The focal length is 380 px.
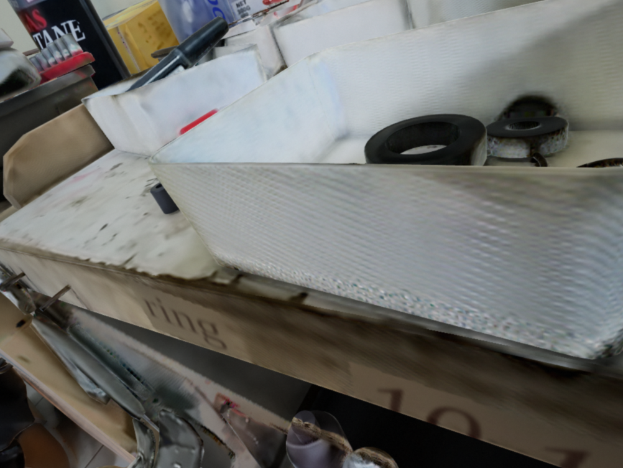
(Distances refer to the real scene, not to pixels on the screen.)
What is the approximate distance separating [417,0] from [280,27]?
11.0 centimetres

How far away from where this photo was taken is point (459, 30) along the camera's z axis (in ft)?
0.40

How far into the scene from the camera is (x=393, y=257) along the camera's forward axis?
0.240 feet

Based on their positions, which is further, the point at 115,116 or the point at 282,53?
the point at 282,53

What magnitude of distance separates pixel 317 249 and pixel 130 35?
552 mm

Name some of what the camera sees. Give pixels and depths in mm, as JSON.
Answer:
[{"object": "black marker pen", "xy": [199, 47], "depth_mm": 298}, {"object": "small oil seal", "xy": [526, 140], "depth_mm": 112}, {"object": "purple-grey bottle", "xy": [315, 437], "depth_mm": 331}, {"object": "locking pliers", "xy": [96, 368], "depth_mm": 276}]

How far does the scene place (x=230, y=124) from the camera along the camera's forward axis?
12.7cm

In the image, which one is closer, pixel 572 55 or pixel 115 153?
pixel 572 55

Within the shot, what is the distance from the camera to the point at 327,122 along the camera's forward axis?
166 millimetres

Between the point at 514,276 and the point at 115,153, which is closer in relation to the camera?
the point at 514,276

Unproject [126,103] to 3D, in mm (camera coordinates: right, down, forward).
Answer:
(-109, -77, 225)

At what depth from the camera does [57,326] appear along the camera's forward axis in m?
0.26

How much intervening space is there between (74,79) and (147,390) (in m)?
0.26

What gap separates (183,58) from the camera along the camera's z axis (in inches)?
11.54

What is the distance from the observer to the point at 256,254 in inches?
4.06

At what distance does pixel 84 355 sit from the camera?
10.68 inches

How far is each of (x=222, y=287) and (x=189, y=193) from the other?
1.28 inches

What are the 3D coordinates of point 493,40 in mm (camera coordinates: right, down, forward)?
(57, -60, 119)
